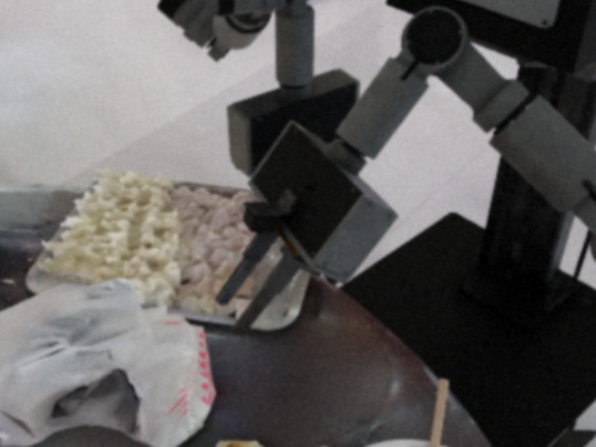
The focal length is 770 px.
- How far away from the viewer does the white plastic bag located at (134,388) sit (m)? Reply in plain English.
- The white plastic bag located at (134,388) sits 0.7 m from the camera.
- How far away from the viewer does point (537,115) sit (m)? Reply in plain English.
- Point (537,115) sits 0.7 m from the camera.
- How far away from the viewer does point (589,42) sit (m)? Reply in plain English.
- Point (589,42) sits 0.9 m from the camera.
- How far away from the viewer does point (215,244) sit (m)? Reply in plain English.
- Point (215,244) sits 1.0 m from the camera.
